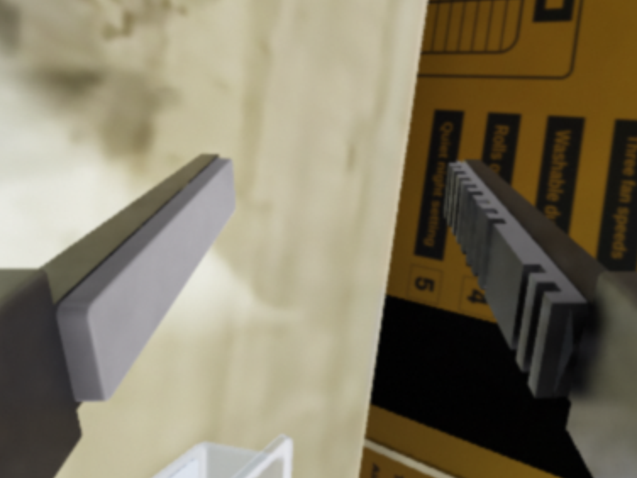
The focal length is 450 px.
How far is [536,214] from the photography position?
6.4 cm

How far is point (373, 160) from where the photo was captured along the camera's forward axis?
19.97 inches

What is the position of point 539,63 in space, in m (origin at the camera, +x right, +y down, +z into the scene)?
(0.290, -0.230, 0.537)

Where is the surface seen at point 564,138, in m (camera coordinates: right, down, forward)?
(0.313, -0.128, 0.526)

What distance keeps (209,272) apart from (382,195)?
10.46 inches

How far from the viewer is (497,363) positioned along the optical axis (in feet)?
3.172

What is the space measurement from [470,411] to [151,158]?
0.663 m

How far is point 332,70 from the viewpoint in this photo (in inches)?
16.12

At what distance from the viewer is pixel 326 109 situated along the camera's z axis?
413 mm

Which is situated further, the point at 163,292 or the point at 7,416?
the point at 163,292

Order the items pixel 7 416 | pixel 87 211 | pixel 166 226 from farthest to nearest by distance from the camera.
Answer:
pixel 87 211 → pixel 166 226 → pixel 7 416

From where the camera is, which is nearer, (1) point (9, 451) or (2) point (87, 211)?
(1) point (9, 451)

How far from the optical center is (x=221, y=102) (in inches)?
12.30

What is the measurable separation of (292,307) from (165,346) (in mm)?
134

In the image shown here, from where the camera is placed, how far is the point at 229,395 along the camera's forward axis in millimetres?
384

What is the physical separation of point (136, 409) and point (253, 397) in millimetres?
116

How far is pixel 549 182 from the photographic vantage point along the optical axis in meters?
0.539

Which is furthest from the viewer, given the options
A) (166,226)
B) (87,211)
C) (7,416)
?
(87,211)

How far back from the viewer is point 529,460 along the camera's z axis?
2.033 feet

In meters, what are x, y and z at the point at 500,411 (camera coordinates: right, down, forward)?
(0.305, 0.280, 0.753)

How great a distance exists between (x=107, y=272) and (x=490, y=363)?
1.024 meters

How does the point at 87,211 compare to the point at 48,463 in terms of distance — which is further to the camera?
the point at 87,211

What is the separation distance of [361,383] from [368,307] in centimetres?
9.9
